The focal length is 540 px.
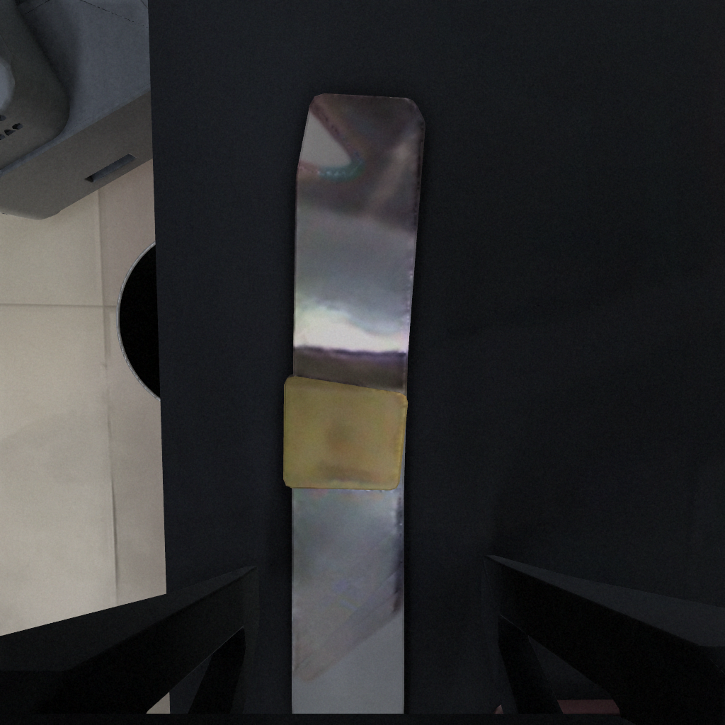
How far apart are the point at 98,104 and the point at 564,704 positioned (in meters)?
0.76

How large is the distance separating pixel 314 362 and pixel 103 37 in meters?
0.73

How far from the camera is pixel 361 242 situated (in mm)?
116

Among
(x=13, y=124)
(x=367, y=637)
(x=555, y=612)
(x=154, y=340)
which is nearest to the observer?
(x=555, y=612)

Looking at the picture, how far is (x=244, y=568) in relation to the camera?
0.12 m

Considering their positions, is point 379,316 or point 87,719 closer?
point 87,719

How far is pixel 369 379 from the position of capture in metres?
0.12

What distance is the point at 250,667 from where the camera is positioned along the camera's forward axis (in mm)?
113

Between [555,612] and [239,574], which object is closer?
[555,612]

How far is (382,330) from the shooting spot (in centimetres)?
11.9

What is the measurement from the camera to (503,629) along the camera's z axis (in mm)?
107

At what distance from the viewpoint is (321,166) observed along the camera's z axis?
11.4cm

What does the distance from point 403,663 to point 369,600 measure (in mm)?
18

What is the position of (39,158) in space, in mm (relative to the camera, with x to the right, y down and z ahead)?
(-404, -255, 680)

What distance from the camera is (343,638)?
0.419 ft

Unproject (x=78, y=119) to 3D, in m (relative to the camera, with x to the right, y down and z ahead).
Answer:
(-0.348, -0.298, 0.666)
